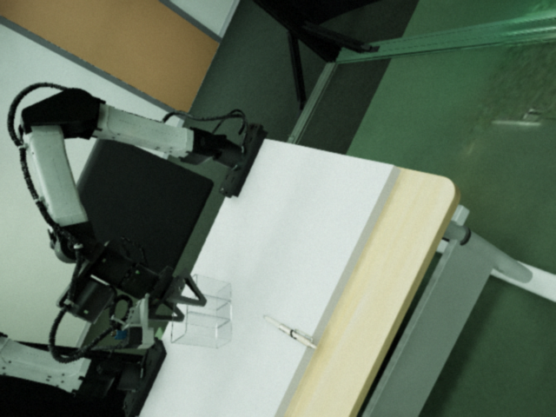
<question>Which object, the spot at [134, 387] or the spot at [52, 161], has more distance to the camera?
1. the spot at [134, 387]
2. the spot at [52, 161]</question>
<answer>1. the spot at [134, 387]</answer>
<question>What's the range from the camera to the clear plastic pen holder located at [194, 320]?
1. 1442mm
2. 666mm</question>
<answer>2. 666mm</answer>
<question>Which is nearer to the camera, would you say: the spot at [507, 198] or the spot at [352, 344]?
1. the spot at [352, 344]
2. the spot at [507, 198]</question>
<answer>1. the spot at [352, 344]</answer>
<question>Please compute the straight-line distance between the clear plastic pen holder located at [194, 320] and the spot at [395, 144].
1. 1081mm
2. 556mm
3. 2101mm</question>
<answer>1. 1081mm</answer>
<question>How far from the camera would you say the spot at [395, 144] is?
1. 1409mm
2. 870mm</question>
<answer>1. 1409mm</answer>
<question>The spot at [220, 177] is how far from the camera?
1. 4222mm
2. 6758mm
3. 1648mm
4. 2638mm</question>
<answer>4. 2638mm</answer>
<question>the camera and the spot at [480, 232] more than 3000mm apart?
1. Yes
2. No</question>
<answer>2. No</answer>
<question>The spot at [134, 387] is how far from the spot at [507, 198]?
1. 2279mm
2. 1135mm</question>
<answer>2. 1135mm</answer>
